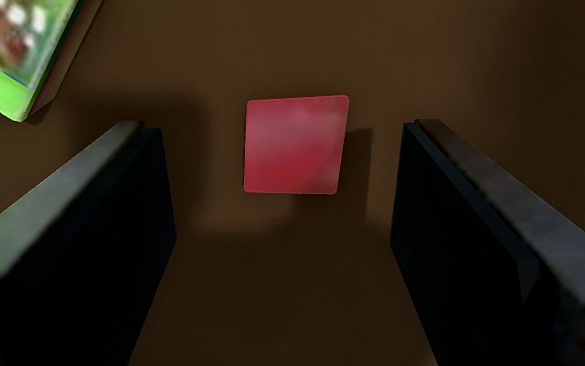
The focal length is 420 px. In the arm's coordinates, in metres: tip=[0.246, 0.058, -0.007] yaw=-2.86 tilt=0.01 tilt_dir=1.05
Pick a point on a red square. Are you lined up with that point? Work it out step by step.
Red square: pixel (313, 134)
Where the gripper would land: (281, 143)
Error right in the picture ≈ 0.007 m
Error up in the picture ≈ 0.002 m
Picture right, in the arm's axes = (cos(yaw), sin(yaw)) = (cos(-2.86), sin(-2.86)) = (-0.961, -0.278)
Picture up, in the arm's axes = (-sin(yaw), cos(yaw)) = (0.278, -0.961)
Move = error right × picture right + error up × picture up = 0.007 × (-0.961, -0.278) + 0.002 × (0.278, -0.961) = (-0.006, -0.004) m
Target = tip + move = (0.246, 0.058) + (-0.006, -0.004) = (0.240, 0.054) m
Length of the move = √((-0.006)² + (-0.004)²) = 0.007 m
Lined up (within 0.02 m)? 0.007 < 0.02, so yes
